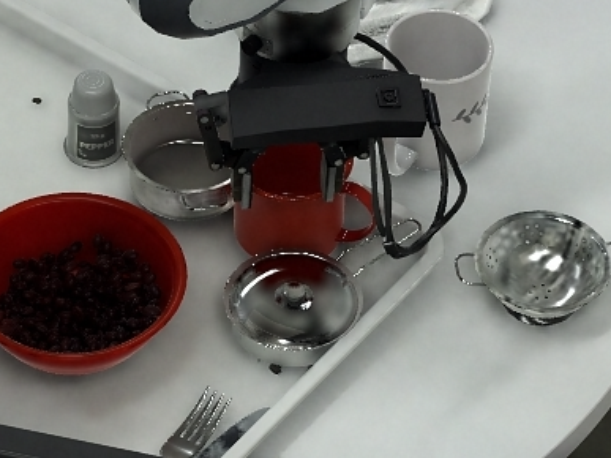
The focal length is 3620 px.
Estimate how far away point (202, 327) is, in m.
2.628
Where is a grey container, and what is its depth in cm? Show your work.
Location: (92, 127)
Edge pixels: (67, 119), (119, 119)
Size in the image = 119 − 67 = 52 px
True size ≈ 3.9 cm
Depth = focal length × true size / size in the image = 3620 × 3.9 / 52 = 271.5 cm
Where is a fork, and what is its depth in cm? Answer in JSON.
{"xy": [179, 449], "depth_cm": 254.0}
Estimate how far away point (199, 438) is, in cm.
255.3
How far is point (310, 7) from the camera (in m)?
2.391
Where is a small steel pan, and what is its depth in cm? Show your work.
Location: (296, 357)
Edge pixels: (227, 316), (363, 296)
Size in the image = √((363 − 227)² + (316 − 296)²) = 137 px
True size ≈ 10.0 cm
Depth = focal length × true size / size in the image = 3620 × 10.0 / 137 = 264.2 cm
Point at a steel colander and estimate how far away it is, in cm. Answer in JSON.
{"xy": [532, 258], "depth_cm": 268.2}
